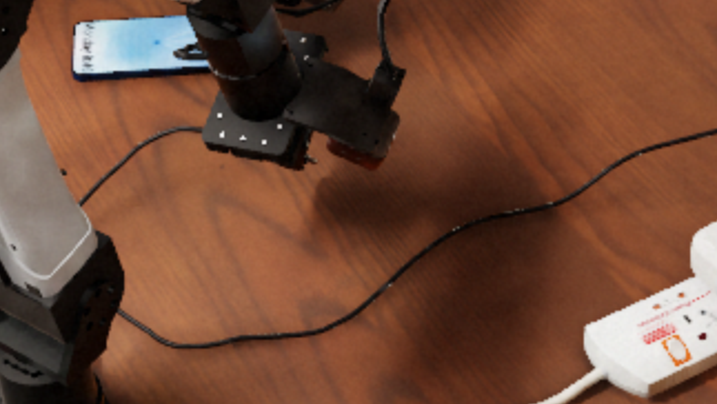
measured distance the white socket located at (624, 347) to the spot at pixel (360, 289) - 0.21 metres.
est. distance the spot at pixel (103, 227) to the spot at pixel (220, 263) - 0.10 metres.
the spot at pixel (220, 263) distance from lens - 1.38 metres.
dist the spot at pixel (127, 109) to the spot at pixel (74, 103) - 0.05 metres.
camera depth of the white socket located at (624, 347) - 1.27 metres.
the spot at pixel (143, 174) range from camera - 1.45 metres.
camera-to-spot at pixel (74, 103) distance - 1.51 metres.
